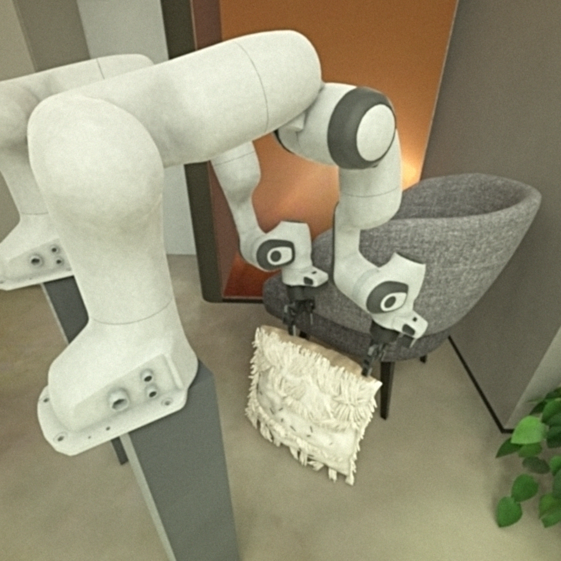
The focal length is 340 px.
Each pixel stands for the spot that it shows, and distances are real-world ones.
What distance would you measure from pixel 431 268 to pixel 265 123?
0.644 meters

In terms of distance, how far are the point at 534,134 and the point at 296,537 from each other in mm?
1476

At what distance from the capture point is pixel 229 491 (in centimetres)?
72.6

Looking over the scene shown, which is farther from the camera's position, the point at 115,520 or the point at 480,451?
the point at 480,451

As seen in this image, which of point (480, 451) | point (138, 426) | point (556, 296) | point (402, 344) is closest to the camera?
point (138, 426)

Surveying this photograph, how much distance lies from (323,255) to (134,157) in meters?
0.791

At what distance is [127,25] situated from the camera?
5.915 ft

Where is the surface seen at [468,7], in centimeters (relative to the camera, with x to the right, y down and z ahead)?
(87.6, -127.4, 159.6)

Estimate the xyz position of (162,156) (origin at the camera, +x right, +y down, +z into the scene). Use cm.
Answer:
(-14.5, -15.2, 42.1)

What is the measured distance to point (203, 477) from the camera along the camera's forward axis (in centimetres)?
64.0

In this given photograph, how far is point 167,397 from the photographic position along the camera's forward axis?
49.1cm

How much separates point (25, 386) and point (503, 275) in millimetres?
1995

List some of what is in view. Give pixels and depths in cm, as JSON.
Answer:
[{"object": "plant", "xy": [549, 504], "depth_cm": 91.3}, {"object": "white fringed pillow", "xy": [294, 395], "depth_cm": 105.2}]

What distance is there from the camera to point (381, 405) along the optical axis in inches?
51.83

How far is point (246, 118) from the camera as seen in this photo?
39.3 centimetres

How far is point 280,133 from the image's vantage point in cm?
54.1

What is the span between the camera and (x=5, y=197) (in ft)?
5.843
